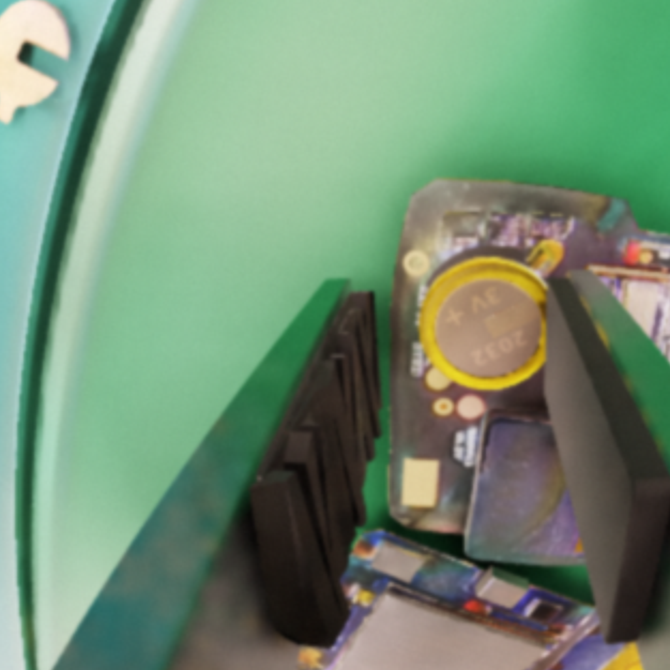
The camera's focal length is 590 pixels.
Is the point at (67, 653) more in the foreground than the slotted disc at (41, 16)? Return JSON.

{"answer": true}

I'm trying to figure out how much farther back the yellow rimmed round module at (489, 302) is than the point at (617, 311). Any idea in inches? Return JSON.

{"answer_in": 0.9}

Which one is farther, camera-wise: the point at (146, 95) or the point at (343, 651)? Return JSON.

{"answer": "point at (343, 651)"}

